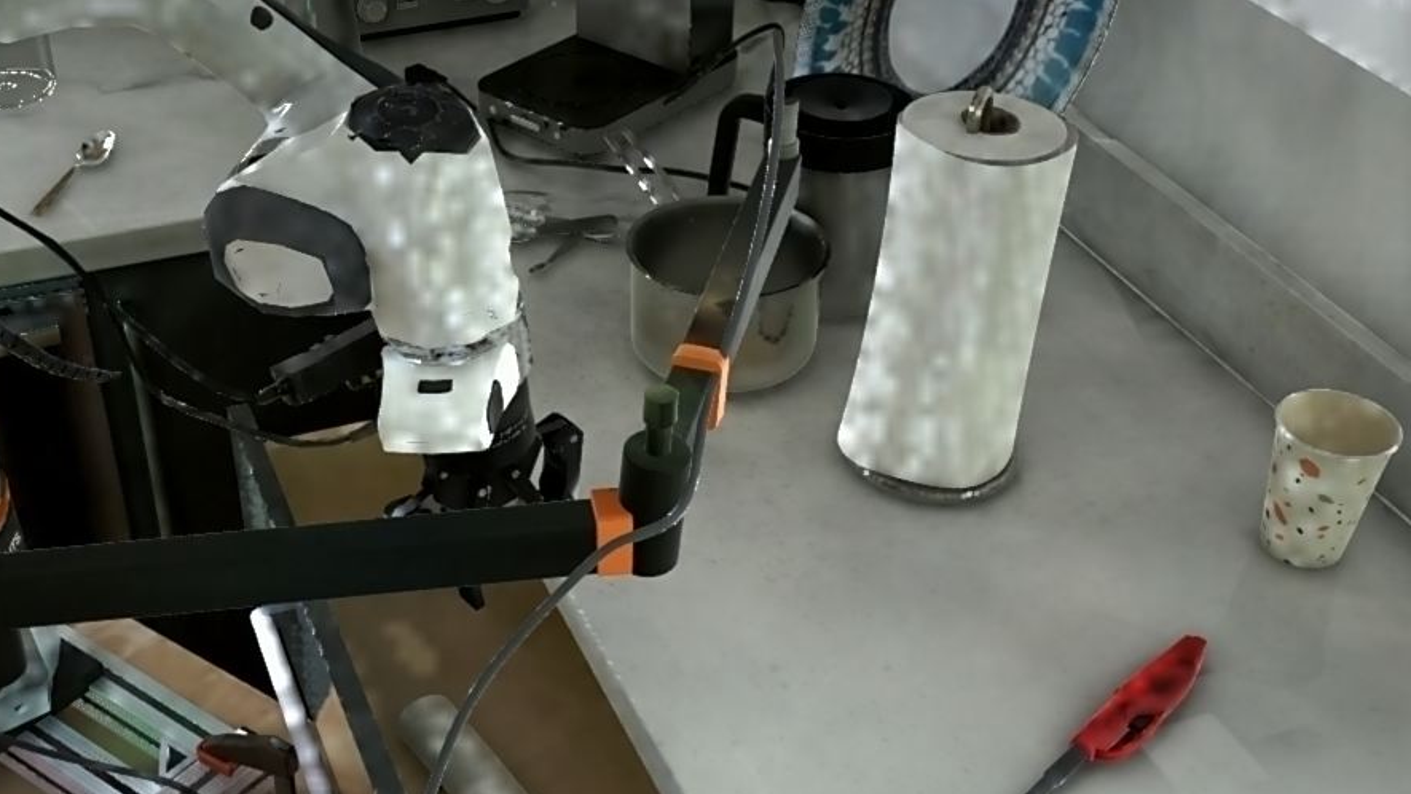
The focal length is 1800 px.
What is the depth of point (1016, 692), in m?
1.23
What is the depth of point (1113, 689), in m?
1.23
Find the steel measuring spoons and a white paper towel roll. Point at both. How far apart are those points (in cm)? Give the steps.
Steel measuring spoons: at (520, 225), depth ≈ 171.6 cm
White paper towel roll: at (931, 287), depth ≈ 129.3 cm
Offset across the image ≈ 33.3 cm
Depth offset = 171.6 - 129.3 = 42.3 cm
Straight-line distance = √(offset across the image² + depth offset²) = √(33.3² + 42.3²) = 53.8 cm
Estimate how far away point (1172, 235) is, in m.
1.58
